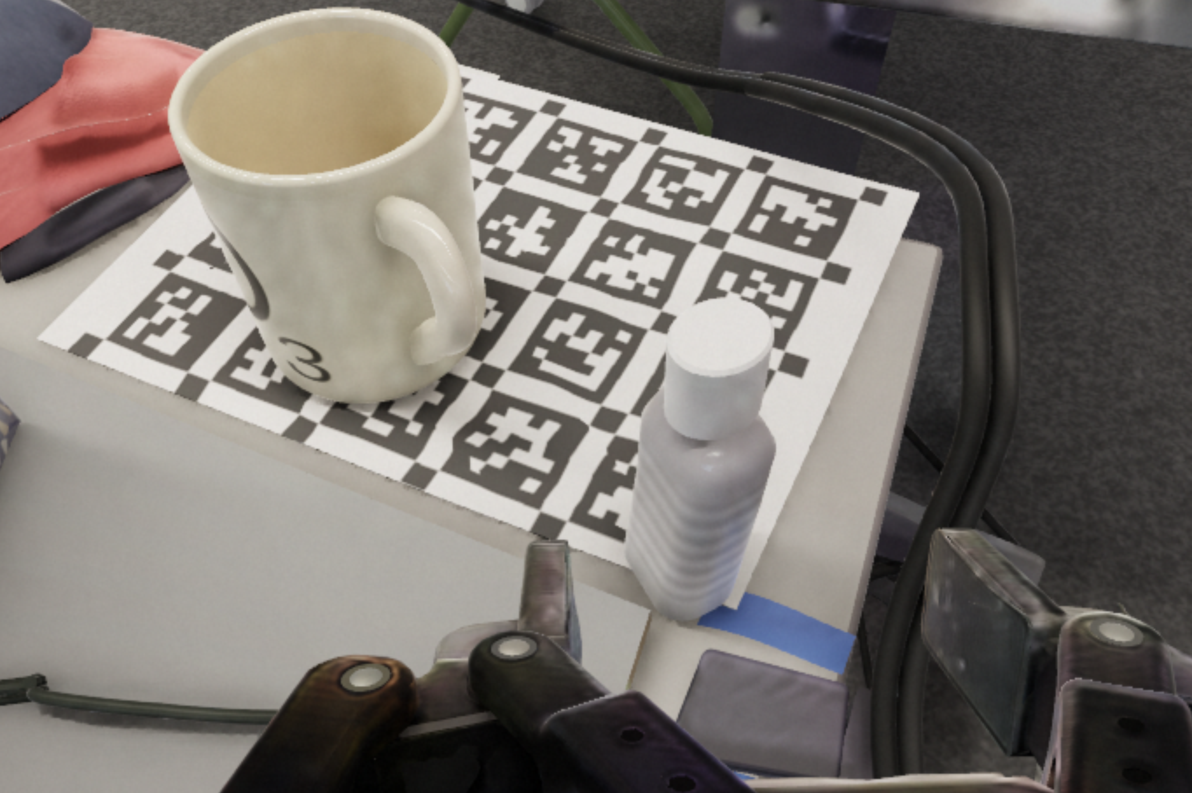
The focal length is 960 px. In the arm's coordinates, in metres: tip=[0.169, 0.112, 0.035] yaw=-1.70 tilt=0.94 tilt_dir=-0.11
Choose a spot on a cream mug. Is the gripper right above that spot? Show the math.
Cream mug: at (367, 128)
Going straight down, the gripper lands at: (691, 768)
Gap right in the image ≈ -0.098 m
Gap up in the image ≈ 0.214 m
Image right, in the arm's axes = (cos(yaw), sin(yaw)) = (cos(-1.70), sin(-1.70)) = (-0.129, -0.992)
Image up, in the arm's axes = (-sin(yaw), cos(yaw)) = (0.992, -0.129)
Move = gap right · image right + gap up · image up = -0.098 · (-0.129, -0.992) + 0.214 · (0.992, -0.129) = (0.225, 0.070) m
Target = tip + move = (0.169, 0.112) + (0.225, 0.070) = (0.394, 0.182) m
Distance to move = √(0.225² + 0.070²) = 0.236 m
Lined up (within 0.02 m)? 0.236 ≥ 0.02, so no
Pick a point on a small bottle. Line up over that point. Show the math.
Small bottle: at (703, 519)
Going straight down, the gripper lands at: (691, 768)
Gap right in the image ≈ 0.002 m
Gap up in the image ≈ 0.046 m
Image right, in the arm's axes = (cos(yaw), sin(yaw)) = (cos(-1.70), sin(-1.70)) = (-0.129, -0.992)
Image up, in the arm's axes = (-sin(yaw), cos(yaw)) = (0.992, -0.129)
Move = gap right · image right + gap up · image up = 0.002 · (-0.129, -0.992) + 0.046 · (0.992, -0.129) = (0.045, -0.008) m
Target = tip + move = (0.169, 0.112) + (0.045, -0.008) = (0.214, 0.104) m
Distance to move = √(0.045² + (-0.008)²) = 0.046 m
Lined up already (within 0.02 m)? 0.046 ≥ 0.02, so no
